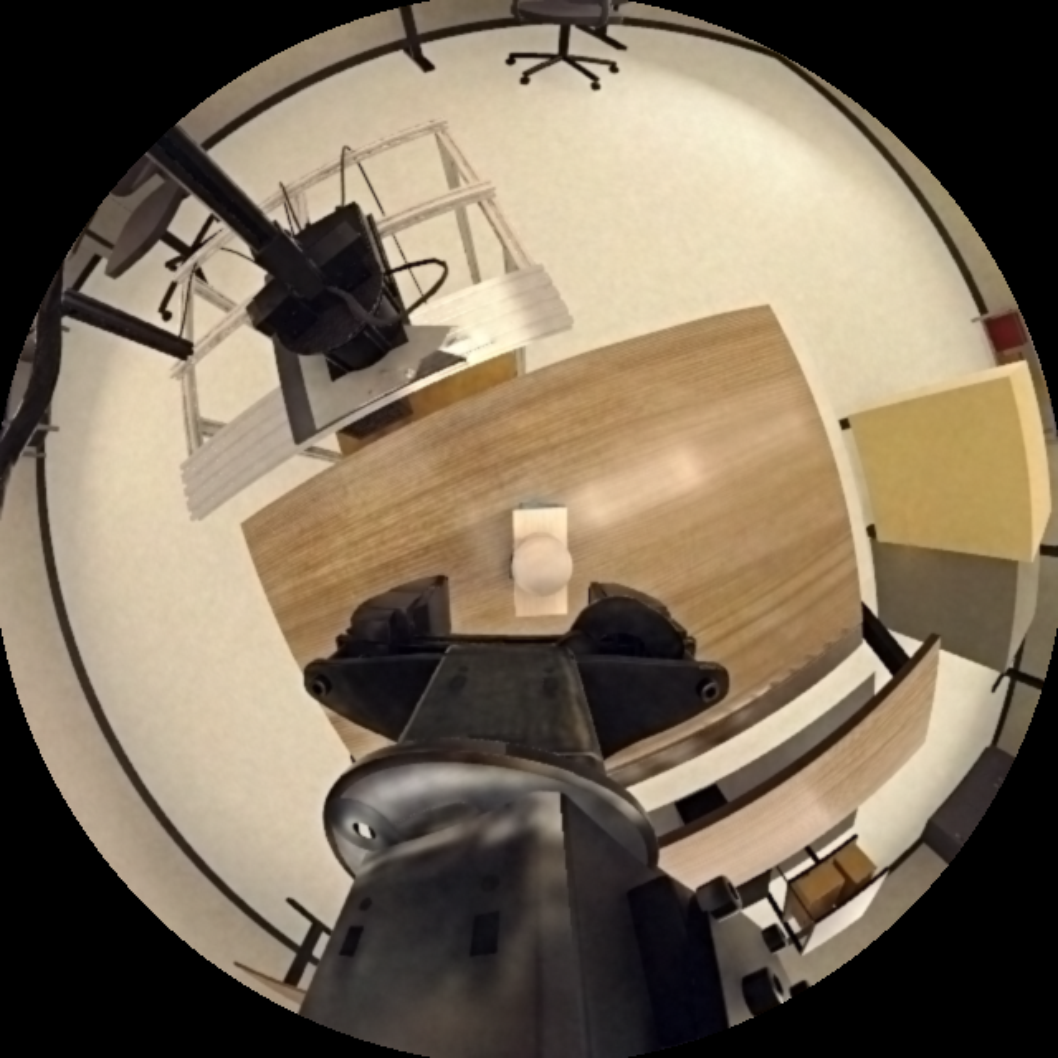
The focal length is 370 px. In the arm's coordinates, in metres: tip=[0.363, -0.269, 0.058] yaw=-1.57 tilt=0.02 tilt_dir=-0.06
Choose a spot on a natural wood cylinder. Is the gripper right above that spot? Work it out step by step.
Natural wood cylinder: pixel (541, 574)
Going straight down, the gripper lands at: (521, 577)
Offset right in the picture ≈ 0.011 m
Offset up in the picture ≈ 0.008 m
Picture right, in the arm's axes = (cos(yaw), sin(yaw)) = (cos(-1.57), sin(-1.57)) = (0.001, -1.000)
Picture up, in the arm's axes = (-sin(yaw), cos(yaw)) = (1.000, 0.001)
Move = offset right × picture right + offset up × picture up = 0.011 × (0.001, -1.000) + 0.008 × (1.000, 0.001) = (0.008, -0.011) m
Goal = tip + move = (0.363, -0.269) + (0.008, -0.011) = (0.371, -0.280) m
Length of the move = √(0.008² + (-0.011)²) = 0.014 m
Lined up (within 0.02 m)? 0.014 < 0.02, so yes
